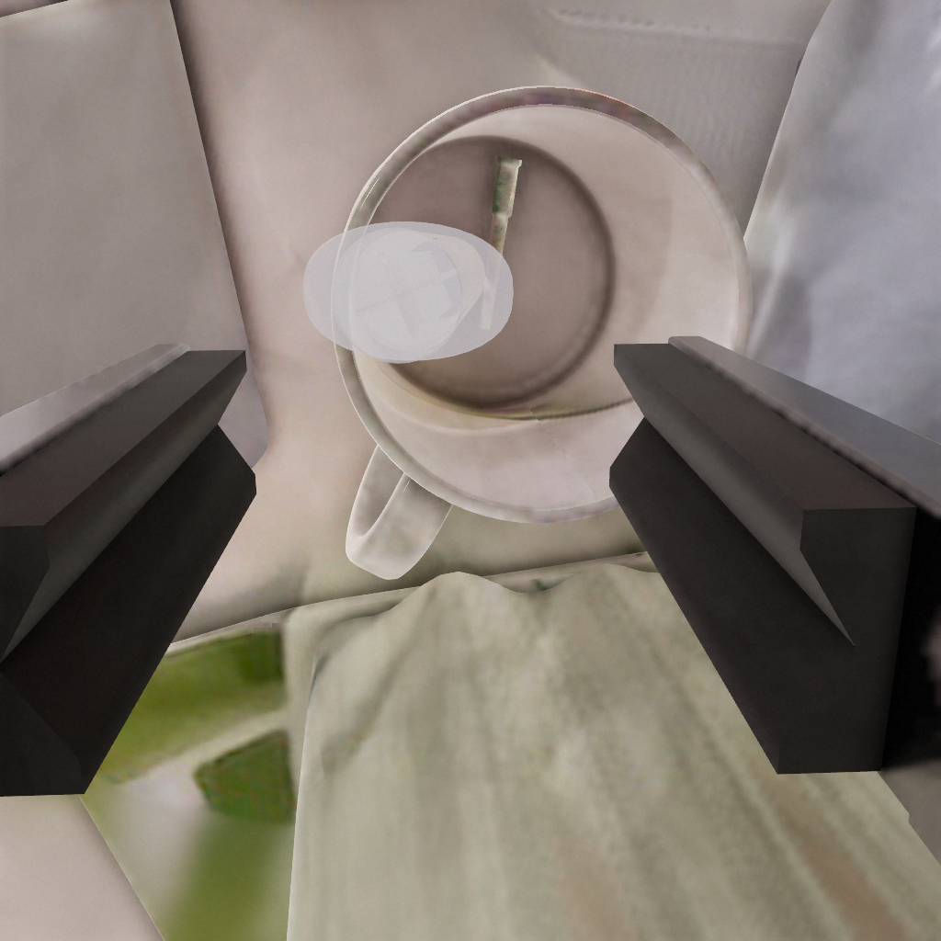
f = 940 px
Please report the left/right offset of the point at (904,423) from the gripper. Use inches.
For the point at (904,423): 3.8in right.

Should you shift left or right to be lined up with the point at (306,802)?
Left for the point at (306,802).

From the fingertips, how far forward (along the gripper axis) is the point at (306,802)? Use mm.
64mm ahead.

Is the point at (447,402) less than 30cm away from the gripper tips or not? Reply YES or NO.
YES.

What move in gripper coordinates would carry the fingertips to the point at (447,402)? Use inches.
Shift 0.2in right, 1.2in down and 5.8in forward.

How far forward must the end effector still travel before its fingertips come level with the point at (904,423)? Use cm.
Approximately 5.5cm.

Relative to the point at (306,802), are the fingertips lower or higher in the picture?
In the picture, the fingertips appear higher than the point at (306,802).

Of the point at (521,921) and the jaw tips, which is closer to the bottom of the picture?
The point at (521,921) is closer to the bottom edge than the jaw tips.

